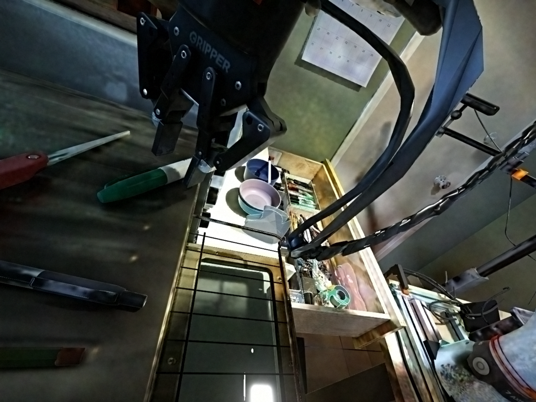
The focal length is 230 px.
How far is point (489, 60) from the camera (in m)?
0.944
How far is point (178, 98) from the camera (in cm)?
18.0
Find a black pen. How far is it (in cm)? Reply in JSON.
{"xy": [12, 269], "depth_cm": 12.0}
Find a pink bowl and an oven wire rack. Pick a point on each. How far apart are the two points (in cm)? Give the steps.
Pink bowl: pixel (256, 190), depth ≈ 65.3 cm
Oven wire rack: pixel (287, 314), depth ≈ 29.6 cm
Gap across the image ≈ 18.9 cm
Depth gap = 65.3 − 29.6 = 35.7 cm
Total distance = √(gap across the image² + depth gap²) = √(18.9² + 35.7²) = 40.4 cm
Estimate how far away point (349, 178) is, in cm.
132.9
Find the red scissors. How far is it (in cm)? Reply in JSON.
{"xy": [14, 173], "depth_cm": 15.1}
